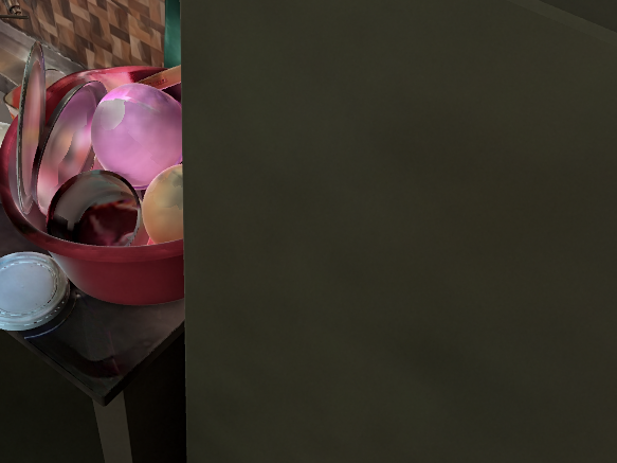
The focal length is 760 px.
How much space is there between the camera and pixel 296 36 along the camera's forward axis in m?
0.65

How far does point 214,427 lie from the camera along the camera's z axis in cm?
124.5

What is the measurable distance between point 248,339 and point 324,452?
207mm

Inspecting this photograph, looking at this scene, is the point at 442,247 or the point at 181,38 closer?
the point at 442,247

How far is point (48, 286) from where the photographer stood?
4.166 feet

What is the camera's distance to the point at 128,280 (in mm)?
1196

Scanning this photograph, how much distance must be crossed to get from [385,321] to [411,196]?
0.18 m

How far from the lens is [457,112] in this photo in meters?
0.60

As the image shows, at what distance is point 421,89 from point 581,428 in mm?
364

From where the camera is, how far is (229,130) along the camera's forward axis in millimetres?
777

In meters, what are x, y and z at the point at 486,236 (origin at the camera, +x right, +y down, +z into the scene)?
(0.152, 0.005, 0.657)

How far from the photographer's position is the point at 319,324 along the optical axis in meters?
0.89

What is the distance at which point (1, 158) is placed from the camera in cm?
119.7

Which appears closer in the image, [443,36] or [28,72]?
[443,36]

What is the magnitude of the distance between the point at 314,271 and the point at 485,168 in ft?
0.88

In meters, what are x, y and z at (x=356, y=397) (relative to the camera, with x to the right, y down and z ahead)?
(0.059, 0.205, 0.931)

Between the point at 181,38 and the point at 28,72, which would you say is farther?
the point at 28,72
